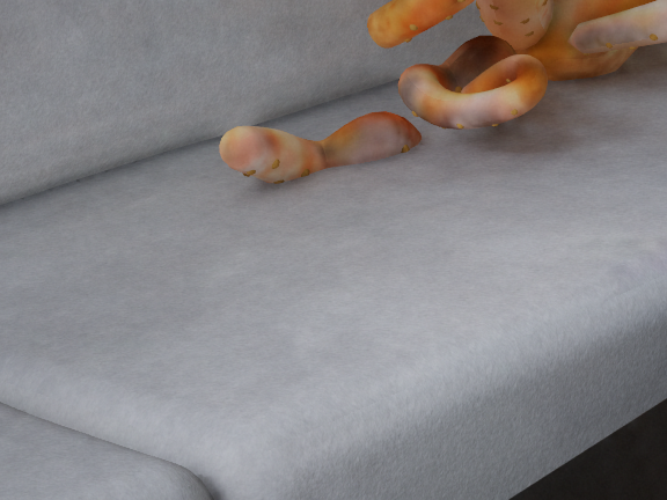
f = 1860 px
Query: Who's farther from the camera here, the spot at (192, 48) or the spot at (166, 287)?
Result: spot at (192, 48)
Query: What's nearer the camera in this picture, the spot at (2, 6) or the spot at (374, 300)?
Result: spot at (374, 300)
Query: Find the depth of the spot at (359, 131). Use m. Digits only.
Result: 1.38
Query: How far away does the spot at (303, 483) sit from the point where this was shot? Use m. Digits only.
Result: 0.91
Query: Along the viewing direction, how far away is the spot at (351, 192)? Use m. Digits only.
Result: 1.30
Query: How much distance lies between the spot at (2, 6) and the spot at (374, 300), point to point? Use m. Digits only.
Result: 0.49
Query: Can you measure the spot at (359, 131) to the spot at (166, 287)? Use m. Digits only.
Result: 0.28
